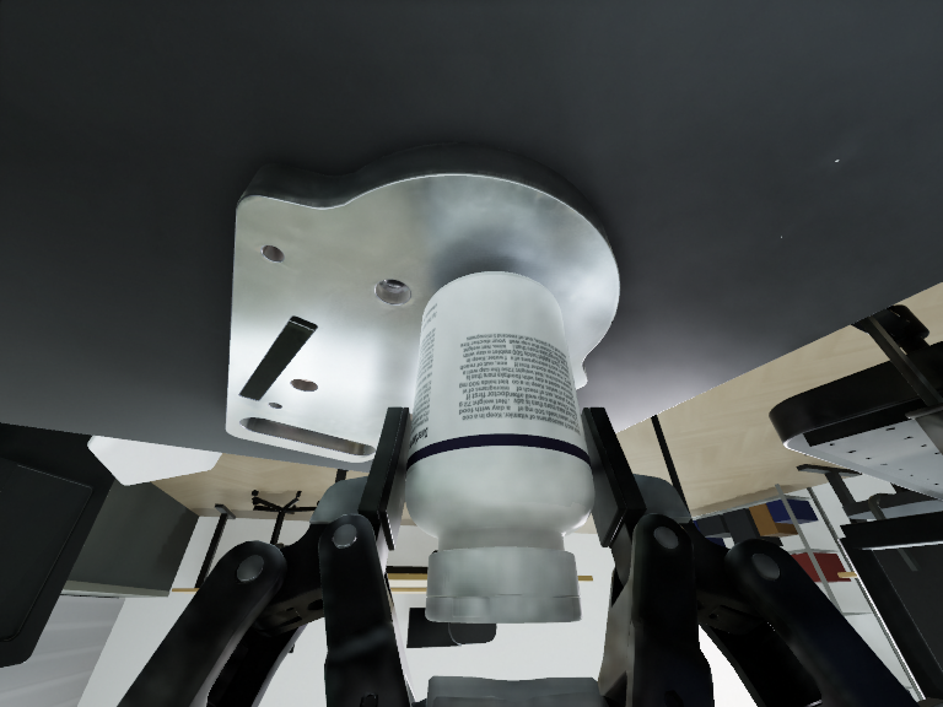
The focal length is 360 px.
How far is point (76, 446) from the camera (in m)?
0.85
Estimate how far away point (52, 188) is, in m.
0.13
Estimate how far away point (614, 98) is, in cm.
11.1
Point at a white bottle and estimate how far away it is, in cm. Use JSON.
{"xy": [494, 433], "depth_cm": 8.9}
